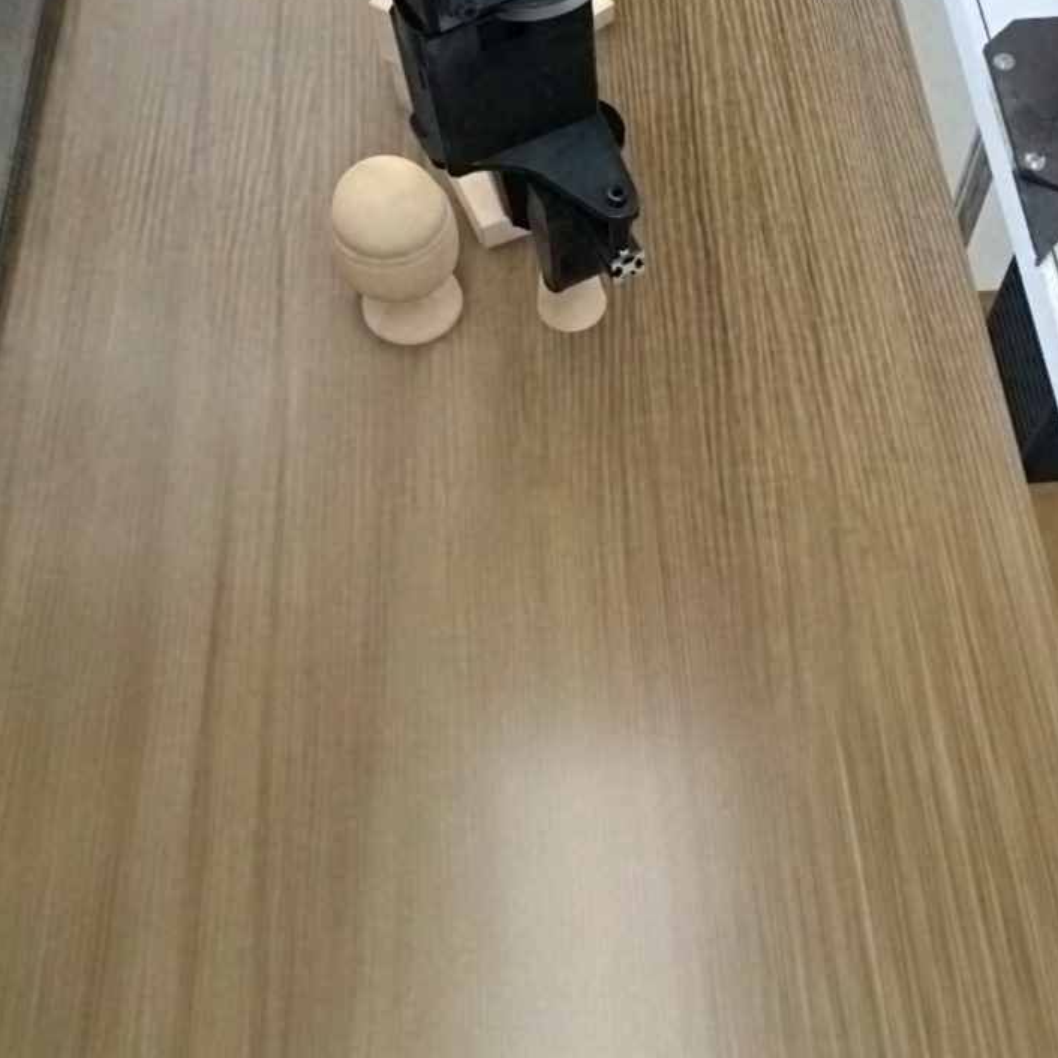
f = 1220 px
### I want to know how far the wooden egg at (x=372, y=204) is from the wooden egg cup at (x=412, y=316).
About 0.065 meters

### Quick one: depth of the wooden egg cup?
About 0.498 meters

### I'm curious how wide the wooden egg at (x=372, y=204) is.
About 0.041 meters

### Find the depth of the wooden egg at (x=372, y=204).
About 0.443 meters

